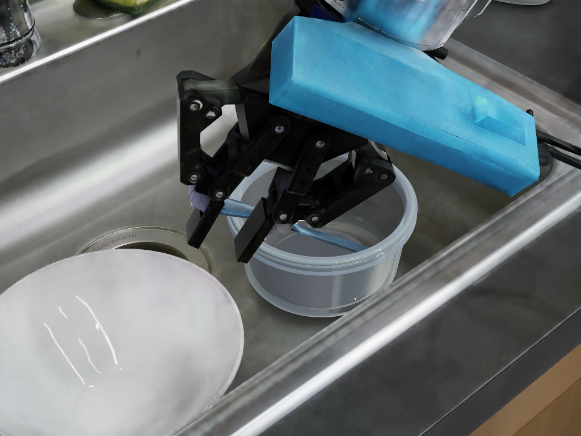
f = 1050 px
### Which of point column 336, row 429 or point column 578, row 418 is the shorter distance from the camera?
Going with point column 336, row 429.

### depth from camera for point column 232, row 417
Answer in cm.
It's about 55.8 cm away.

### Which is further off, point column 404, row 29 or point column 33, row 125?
Point column 33, row 125 is the more distant one.

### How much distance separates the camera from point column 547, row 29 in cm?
Roughly 86.2 cm.

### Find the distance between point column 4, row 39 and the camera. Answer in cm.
It's roughly 81.3 cm from the lens.

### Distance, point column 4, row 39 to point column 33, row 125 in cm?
They're about 7.8 cm apart.

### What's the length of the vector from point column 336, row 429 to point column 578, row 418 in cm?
About 33.5 cm apart.

